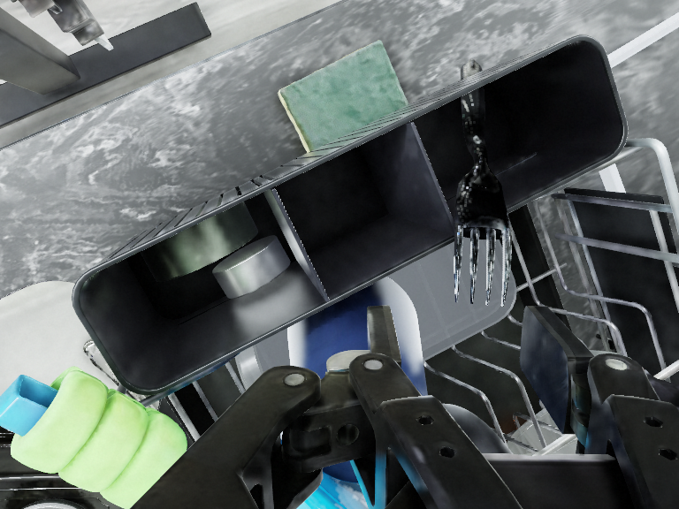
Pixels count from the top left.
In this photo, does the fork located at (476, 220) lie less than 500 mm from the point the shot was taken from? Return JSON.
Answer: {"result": true}
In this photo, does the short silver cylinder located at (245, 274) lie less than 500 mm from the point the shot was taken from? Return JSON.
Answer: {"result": true}
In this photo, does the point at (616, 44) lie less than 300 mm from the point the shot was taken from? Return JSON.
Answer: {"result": false}
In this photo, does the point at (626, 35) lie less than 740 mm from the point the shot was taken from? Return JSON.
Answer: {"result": true}
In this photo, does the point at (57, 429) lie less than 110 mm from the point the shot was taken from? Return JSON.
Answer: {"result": false}
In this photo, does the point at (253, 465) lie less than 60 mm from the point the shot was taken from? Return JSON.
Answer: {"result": false}
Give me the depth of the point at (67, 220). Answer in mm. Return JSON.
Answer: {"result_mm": 351}
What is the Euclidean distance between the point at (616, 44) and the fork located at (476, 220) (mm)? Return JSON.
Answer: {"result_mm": 290}
